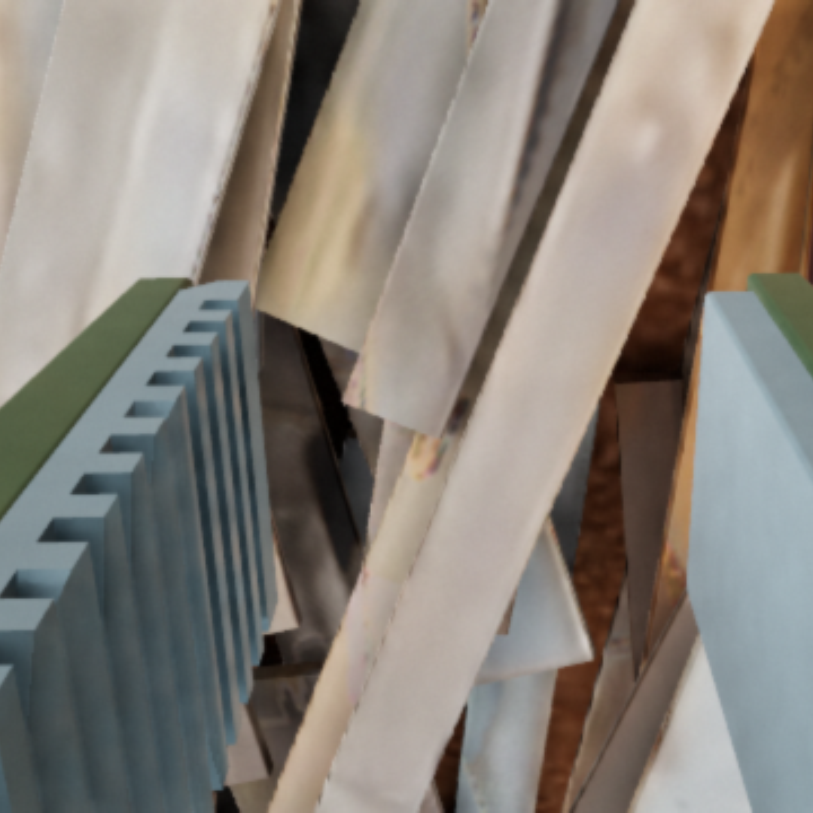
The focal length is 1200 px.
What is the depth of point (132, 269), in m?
0.194
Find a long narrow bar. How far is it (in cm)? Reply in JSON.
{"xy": [599, 299], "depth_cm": 20.6}
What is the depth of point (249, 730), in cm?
25.3
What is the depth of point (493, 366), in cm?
21.2
